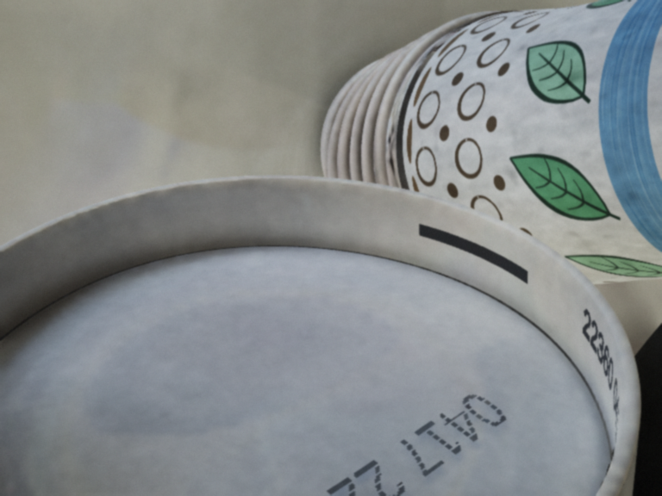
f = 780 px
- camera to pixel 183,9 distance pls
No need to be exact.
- roughly 26 cm
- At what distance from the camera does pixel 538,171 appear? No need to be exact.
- roughly 17 cm
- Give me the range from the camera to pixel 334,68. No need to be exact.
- roughly 27 cm
